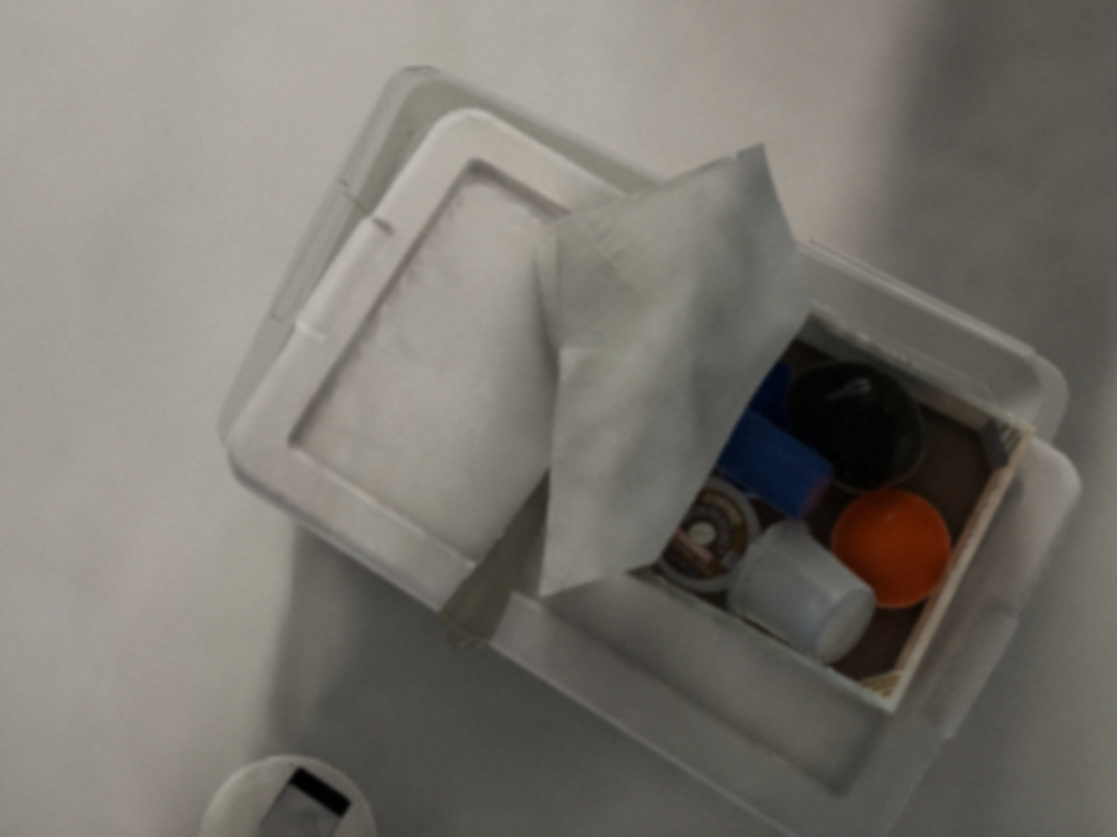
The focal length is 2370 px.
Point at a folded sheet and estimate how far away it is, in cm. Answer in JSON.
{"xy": [631, 394], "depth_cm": 100.0}
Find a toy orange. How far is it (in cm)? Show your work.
Pixel: (898, 558)
Edge pixels: (855, 500), (934, 589)
Apparent size = √((934 − 855)² + (589 − 500)²) = 119 px
True size ≈ 4.9 cm
Depth = focal length × true size / apparent size = 2370 × 4.9 / 119 = 97.6 cm
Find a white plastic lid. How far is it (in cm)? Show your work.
Pixel: (455, 386)
Edge pixels: (326, 541), (571, 161)
Apparent size = √((571 − 326)² + (541 − 161)²) = 452 px
True size ≈ 20.4 cm
Depth = focal length × true size / apparent size = 2370 × 20.4 / 452 = 107.0 cm
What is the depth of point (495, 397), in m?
1.059
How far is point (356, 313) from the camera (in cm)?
105.7
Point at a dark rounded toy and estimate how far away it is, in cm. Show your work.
Pixel: (873, 434)
Edge pixels: (806, 368), (909, 476)
Apparent size = √((909 − 806)² + (476 − 368)²) = 149 px
True size ≈ 6.3 cm
Depth = focal length × true size / apparent size = 2370 × 6.3 / 149 = 100.2 cm
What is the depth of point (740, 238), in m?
1.015
